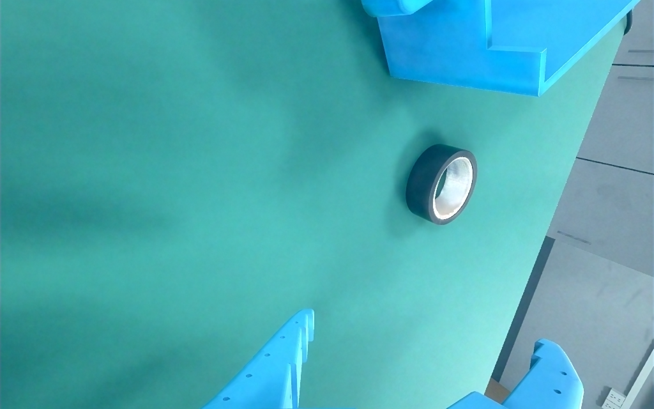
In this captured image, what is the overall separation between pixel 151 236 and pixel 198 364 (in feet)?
0.255

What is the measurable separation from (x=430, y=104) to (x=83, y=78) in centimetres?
17.7

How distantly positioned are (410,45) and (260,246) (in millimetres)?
120

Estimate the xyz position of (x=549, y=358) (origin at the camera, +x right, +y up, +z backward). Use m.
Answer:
(0.067, -0.046, -0.103)

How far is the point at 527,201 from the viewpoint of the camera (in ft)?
1.192

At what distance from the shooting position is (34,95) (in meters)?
0.102

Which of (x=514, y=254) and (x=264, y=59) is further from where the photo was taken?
(x=514, y=254)

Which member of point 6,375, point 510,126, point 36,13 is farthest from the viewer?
point 510,126

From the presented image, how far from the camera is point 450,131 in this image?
0.236 m

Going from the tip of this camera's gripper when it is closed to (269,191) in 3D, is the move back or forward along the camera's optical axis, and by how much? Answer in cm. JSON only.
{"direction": "forward", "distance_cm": 2.6}

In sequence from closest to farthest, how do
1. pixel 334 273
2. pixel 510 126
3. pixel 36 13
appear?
pixel 36 13 < pixel 334 273 < pixel 510 126

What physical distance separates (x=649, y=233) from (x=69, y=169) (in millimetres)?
1913

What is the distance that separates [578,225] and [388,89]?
1.818 m

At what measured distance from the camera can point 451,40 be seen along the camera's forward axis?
143 millimetres

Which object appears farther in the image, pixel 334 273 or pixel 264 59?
pixel 334 273

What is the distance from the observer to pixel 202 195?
14.5cm

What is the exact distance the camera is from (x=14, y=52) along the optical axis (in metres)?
0.097

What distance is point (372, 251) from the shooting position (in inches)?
9.05

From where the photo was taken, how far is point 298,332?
11.5 cm

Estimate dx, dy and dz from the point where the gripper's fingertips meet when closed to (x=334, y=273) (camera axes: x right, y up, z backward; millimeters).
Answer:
(-4, 1, -75)

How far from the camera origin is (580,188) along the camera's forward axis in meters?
1.578

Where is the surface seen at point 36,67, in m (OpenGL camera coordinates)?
(-0.085, 0.040, -0.101)

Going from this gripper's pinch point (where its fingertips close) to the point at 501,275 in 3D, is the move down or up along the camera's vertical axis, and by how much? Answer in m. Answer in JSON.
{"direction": "down", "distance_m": 0.037}

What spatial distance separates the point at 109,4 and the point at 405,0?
0.309 feet

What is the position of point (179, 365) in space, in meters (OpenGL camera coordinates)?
(-0.072, -0.078, -0.167)

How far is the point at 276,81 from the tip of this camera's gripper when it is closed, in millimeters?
101

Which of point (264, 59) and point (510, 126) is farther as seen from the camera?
point (510, 126)
